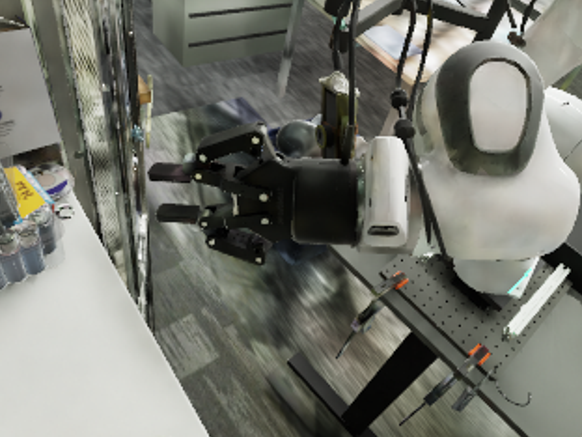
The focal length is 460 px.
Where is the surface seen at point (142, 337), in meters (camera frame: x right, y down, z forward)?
(-0.113, 0.092, 0.354)

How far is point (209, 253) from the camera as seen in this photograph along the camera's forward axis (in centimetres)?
209.6

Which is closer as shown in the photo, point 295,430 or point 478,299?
point 478,299

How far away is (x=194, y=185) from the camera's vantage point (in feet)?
7.716

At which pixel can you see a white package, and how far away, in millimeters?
(4,101), 356 millimeters

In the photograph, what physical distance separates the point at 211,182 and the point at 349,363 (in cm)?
164.0

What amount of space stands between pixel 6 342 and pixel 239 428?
4.754 ft

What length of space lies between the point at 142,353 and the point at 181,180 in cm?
14.1

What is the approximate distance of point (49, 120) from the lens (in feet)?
1.267

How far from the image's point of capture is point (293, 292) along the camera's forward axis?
6.702 ft

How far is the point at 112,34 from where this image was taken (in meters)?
0.545

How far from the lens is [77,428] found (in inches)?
12.02

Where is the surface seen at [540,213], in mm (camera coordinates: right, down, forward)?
(194, -3, 349)

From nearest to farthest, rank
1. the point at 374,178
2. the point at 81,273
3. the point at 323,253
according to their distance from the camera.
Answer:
the point at 374,178
the point at 81,273
the point at 323,253

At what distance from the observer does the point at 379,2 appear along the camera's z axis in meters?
0.791

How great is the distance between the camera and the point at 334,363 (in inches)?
73.03

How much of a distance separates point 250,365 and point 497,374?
111.3cm

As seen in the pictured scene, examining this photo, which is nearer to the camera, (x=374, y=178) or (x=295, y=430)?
(x=374, y=178)
